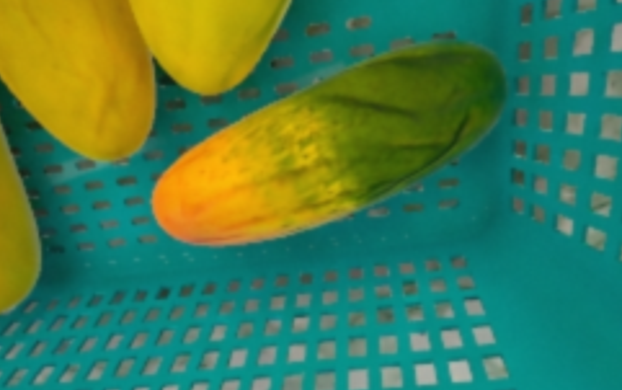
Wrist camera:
> From the camera's point of view, how much farther is point (70,50) than point (594,89) (cm)? Round it.
2 centimetres
> Between the green orange papaya located at (318,140) and point (70,50), what's the distance?
A. 8 centimetres B. 4 centimetres
A.
> From where this photo was taken, how far away is the green orange papaya located at (318,140)?
A. 12 centimetres B. 9 centimetres C. 18 centimetres D. 6 centimetres
A.
> Which sits in front relative to the camera, point (427,251) or point (138,96)?
A. point (138,96) B. point (427,251)
A.
